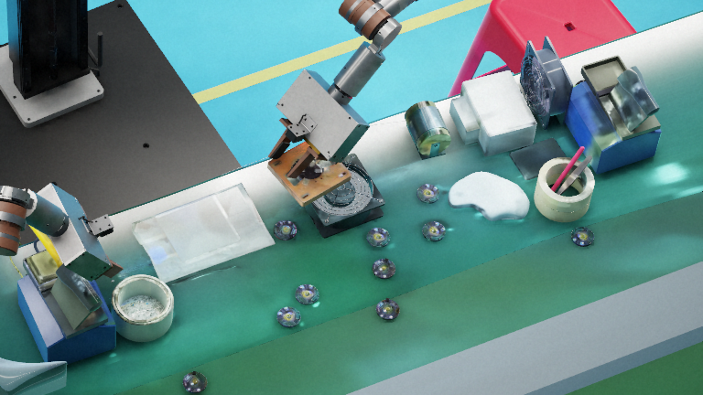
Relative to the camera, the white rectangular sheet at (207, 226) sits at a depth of 4.49 m.
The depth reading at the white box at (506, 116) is 4.61 m.
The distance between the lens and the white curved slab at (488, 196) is 4.55 m.
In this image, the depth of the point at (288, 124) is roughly 4.41 m.
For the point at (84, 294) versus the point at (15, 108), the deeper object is the point at (15, 108).
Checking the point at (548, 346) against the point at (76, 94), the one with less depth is the point at (548, 346).
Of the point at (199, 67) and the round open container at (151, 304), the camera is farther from the point at (199, 67).
